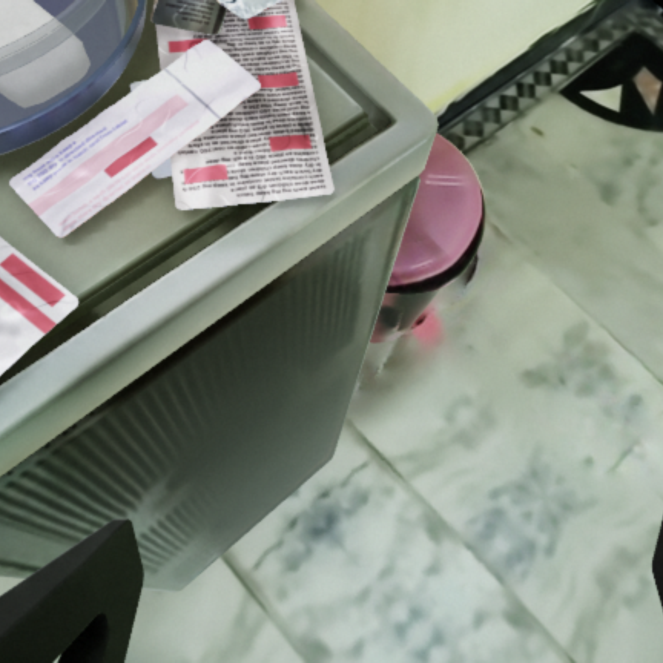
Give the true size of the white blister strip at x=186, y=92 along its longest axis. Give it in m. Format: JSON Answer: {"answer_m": 0.116}
